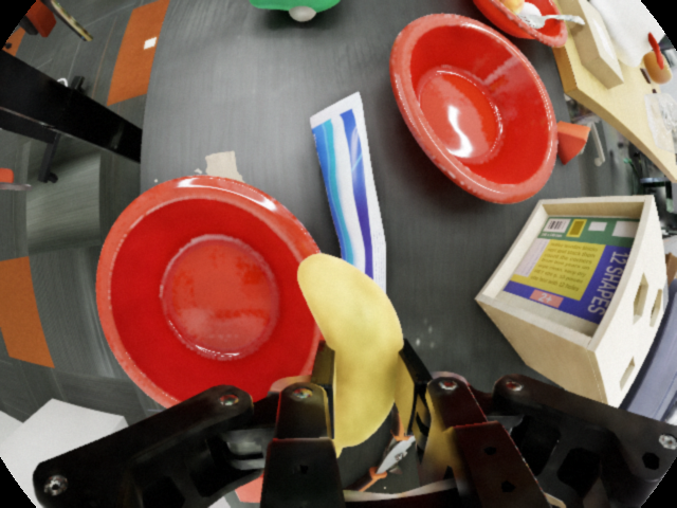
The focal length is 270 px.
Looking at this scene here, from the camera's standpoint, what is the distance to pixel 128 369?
145 mm

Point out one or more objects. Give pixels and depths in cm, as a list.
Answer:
- toothpaste tube [334, 156]: 17.3 cm
- red bowl [478, 88]: 21.6 cm
- wooden shape sorter cube [587, 277]: 14.8 cm
- toy banana [348, 297]: 8.8 cm

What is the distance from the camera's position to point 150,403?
2.901 feet

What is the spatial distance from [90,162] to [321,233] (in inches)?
47.52

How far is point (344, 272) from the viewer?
0.297 feet

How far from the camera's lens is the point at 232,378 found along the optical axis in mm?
188

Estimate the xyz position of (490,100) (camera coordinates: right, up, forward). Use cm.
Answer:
(15.7, 15.9, 21.9)

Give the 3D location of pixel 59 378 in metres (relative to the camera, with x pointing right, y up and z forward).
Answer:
(-1.484, -0.662, 0.782)

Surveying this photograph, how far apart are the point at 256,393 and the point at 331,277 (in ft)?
0.459

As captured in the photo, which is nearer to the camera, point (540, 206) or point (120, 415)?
point (540, 206)

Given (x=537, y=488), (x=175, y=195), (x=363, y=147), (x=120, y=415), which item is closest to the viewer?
(x=537, y=488)

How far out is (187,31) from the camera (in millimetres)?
168

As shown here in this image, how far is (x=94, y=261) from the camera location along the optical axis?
79.5 cm

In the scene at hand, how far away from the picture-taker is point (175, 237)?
178 mm

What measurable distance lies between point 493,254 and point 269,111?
0.788 feet

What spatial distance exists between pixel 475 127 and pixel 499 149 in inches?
1.33

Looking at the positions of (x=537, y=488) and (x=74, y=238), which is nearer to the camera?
(x=537, y=488)

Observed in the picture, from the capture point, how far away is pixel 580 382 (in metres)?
0.146
